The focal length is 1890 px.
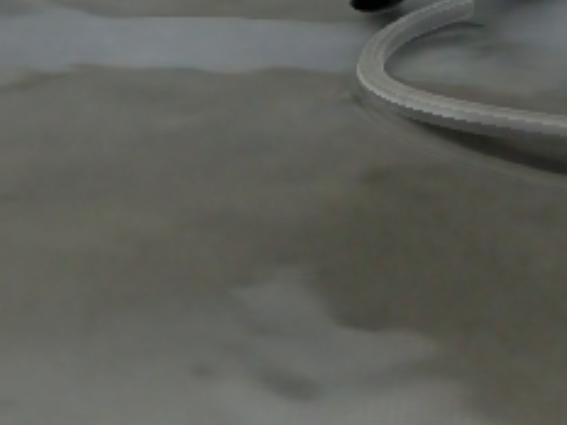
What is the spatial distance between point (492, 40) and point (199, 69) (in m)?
0.068

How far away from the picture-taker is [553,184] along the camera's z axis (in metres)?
0.307

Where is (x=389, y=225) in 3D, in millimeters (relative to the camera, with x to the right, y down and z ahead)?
(16, 2, 286)

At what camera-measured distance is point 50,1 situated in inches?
17.24

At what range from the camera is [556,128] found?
31.5 centimetres

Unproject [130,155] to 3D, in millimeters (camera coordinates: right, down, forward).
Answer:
(-26, -10, 319)

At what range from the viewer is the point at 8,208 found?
0.291 m

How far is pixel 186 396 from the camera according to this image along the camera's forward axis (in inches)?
8.85

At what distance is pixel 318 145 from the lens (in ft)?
1.071

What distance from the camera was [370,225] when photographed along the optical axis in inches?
11.24

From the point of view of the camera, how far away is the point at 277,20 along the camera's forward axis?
42.0 cm

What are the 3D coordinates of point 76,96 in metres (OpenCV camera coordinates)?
(-0.039, -0.022, 0.356)

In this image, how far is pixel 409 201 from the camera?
297 mm
